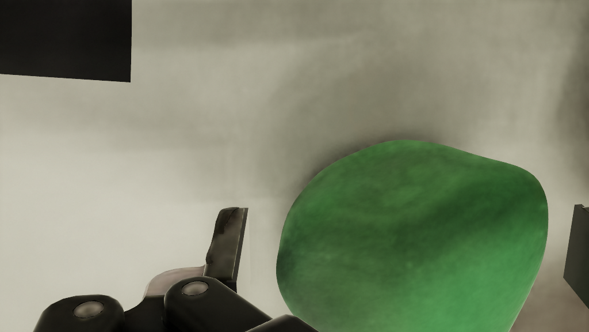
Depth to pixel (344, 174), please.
16 cm
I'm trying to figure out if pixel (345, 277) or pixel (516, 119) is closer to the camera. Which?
pixel (345, 277)
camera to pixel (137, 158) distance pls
17 cm
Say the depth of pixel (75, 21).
15 cm
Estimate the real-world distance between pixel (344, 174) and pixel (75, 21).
8 cm
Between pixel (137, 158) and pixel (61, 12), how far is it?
4 cm
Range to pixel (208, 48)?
16 cm
